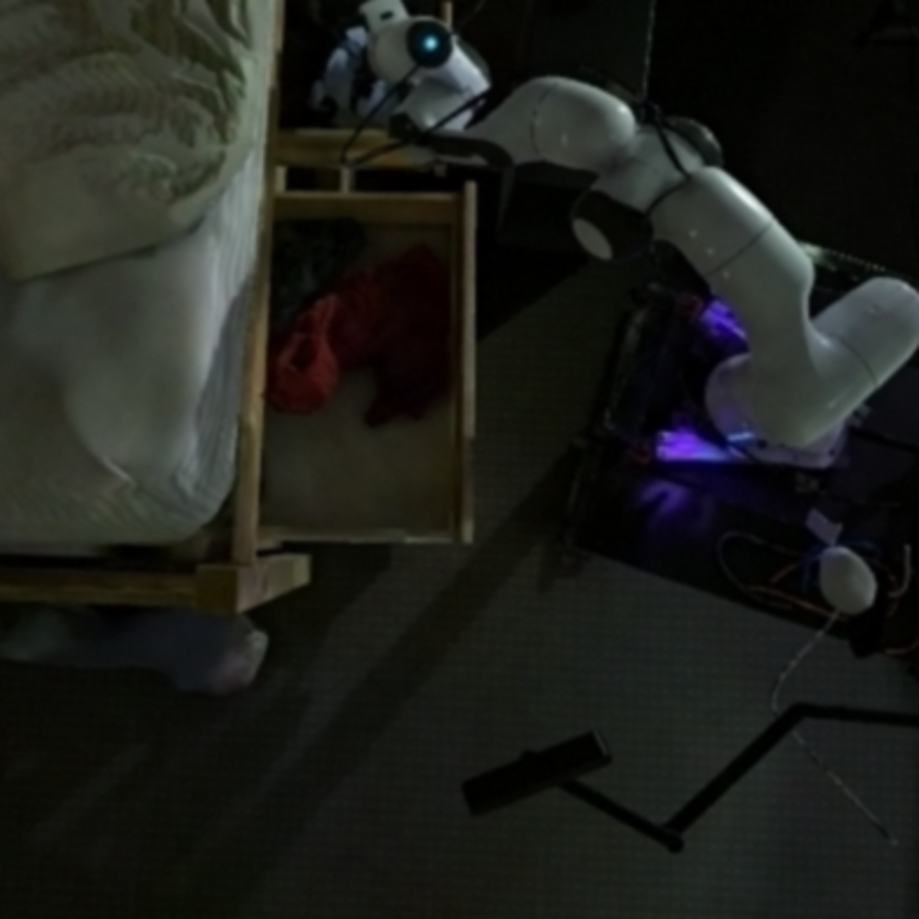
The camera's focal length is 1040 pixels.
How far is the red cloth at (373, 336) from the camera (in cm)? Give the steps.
Physical span ≈ 31.7 cm
Edge pixels: (275, 336), (450, 336)
Span in the image = 450 - 275 = 175 px
Depth = focal length * physical span / span in the image = 1040 * 31.7 / 175 = 188.4 cm
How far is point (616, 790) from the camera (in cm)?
234.7
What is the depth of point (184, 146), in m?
1.31
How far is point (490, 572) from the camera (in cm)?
241.4
